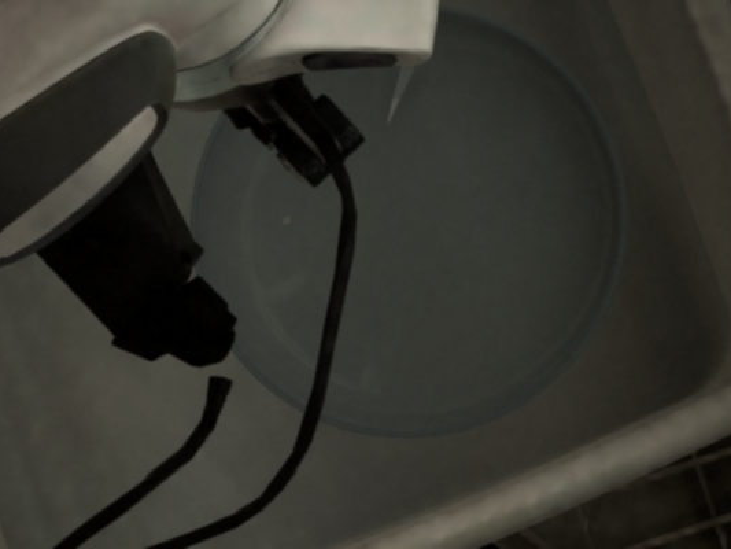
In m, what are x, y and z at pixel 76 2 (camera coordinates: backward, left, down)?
(-0.707, 0.080, -0.075)

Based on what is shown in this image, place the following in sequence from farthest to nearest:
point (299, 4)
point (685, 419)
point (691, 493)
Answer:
point (691, 493)
point (685, 419)
point (299, 4)

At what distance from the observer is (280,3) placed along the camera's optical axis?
0.815 meters

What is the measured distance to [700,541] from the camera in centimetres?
112.8

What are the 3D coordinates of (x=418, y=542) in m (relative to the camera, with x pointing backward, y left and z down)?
(-0.936, -0.020, 0.098)

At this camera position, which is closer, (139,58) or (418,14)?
(139,58)

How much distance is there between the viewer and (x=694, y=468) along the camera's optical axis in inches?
44.54

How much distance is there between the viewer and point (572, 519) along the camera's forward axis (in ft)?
3.735

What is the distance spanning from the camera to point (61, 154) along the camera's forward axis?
73.1cm

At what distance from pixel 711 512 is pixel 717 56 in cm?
25.3

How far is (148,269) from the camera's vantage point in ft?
2.804

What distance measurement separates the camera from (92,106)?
73.1 cm

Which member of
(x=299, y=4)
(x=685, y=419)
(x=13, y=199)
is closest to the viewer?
(x=13, y=199)

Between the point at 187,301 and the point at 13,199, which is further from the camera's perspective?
the point at 187,301

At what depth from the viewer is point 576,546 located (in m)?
1.137

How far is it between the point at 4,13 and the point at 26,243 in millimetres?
94

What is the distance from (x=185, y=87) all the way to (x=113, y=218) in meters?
0.052

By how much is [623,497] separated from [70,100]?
0.477 m

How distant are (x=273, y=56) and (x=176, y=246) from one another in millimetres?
74

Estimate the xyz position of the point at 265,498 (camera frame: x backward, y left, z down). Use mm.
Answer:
(-889, 35, 78)

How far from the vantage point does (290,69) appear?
0.849m

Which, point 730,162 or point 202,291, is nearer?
point 202,291
